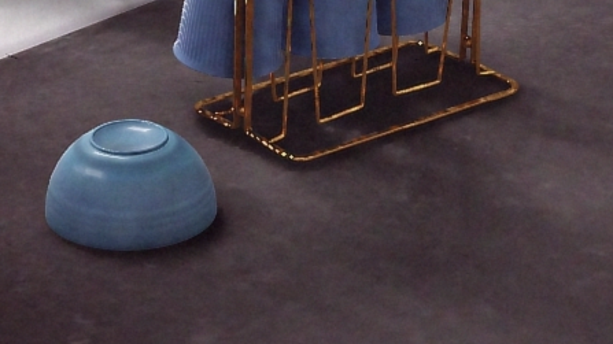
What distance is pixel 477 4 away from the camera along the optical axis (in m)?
1.789

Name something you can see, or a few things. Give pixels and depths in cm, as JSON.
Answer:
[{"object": "blue bowl", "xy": [135, 188], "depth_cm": 155.6}]

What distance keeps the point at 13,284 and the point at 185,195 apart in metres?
0.134

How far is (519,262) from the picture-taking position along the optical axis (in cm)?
155.0

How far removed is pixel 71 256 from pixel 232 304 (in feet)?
0.422

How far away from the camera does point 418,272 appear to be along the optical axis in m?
1.538

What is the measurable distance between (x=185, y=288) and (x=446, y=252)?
0.181 meters

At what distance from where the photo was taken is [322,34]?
175.0 cm

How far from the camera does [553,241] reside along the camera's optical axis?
1.578 meters

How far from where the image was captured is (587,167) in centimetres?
168.4

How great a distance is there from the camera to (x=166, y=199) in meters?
1.562

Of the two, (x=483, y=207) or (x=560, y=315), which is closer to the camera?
(x=560, y=315)

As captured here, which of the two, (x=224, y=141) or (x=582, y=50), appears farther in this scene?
(x=582, y=50)

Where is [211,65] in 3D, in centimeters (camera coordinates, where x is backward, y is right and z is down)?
(-172.3, -7.1, -8.0)

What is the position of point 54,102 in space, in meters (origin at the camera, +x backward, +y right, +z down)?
(-1.789, -0.196, -0.054)

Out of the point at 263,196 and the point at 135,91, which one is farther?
the point at 135,91

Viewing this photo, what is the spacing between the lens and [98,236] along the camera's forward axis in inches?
61.47

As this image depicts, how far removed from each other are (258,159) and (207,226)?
0.386 feet
